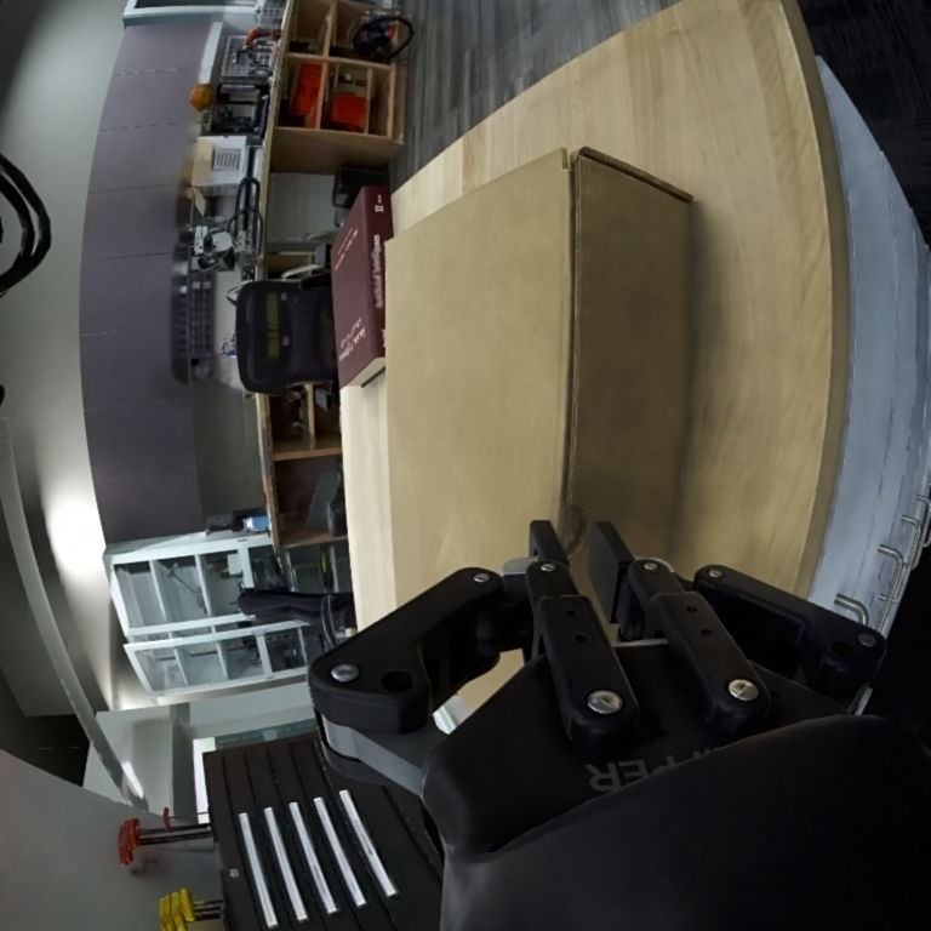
(1) Is the surface at 589,526 at a distance of less than 70 mm from the tips of the gripper fingers?
Solution: Yes.
(2) State the lateral offset of the surface at 747,527 with respect to the gripper tips. (in mm)
Solution: 95 mm to the right.
(3) Is the gripper pointing at the surface at 794,527 tightly enough, meaning within 50 mm?
Solution: No.
(4) How far away along the pointing direction is the surface at 747,527 from the gripper fingertips? (in mm)
Solution: 29 mm.
(5) What is the remaining forward travel for the fingers to reach the surface at 794,527? (in mm)
Solution: 7 mm.
